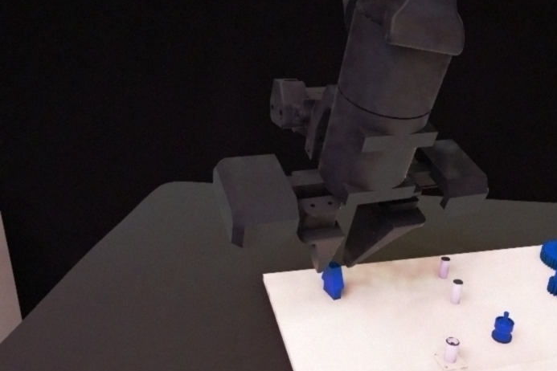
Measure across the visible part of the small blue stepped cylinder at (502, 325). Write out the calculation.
Real size ≈ 2.3 cm
Opposite edges: (500, 342), (505, 311)
Size in the image = sqrt((505 - 500)^2 + (342 - 311)^2) = 31 px
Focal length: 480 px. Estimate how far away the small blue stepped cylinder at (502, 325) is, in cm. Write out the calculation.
Distance = focal length * real size / size in the image = 480 * 2.3 / 31 = 35.6 cm
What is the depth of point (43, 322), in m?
0.357
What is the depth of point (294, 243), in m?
0.492
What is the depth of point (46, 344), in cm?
33.4
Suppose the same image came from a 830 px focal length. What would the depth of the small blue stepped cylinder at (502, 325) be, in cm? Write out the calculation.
Distance = focal length * real size / size in the image = 830 * 2.3 / 31 = 61.6 cm
